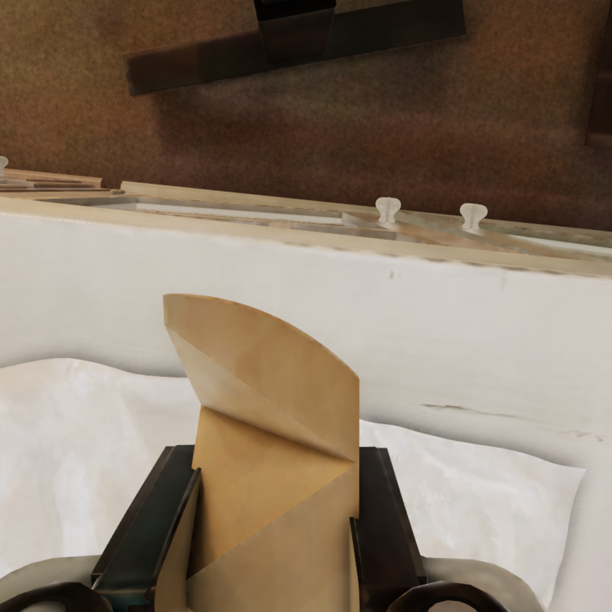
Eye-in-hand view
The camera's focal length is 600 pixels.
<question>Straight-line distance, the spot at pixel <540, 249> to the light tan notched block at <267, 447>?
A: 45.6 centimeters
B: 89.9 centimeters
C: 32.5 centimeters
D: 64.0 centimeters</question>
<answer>A</answer>
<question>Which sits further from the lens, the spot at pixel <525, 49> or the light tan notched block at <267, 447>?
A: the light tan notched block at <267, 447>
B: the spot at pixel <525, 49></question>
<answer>B</answer>
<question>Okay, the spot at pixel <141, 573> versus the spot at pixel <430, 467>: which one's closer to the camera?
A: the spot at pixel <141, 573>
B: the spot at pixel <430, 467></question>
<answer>A</answer>
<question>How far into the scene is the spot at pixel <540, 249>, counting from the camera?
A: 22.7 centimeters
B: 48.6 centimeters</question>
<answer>B</answer>
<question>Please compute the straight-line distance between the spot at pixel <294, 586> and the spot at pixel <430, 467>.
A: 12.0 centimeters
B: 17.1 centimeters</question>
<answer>A</answer>
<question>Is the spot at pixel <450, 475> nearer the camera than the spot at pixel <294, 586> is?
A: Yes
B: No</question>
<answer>B</answer>
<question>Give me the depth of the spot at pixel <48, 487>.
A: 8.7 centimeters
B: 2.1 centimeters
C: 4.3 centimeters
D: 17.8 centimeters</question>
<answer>D</answer>
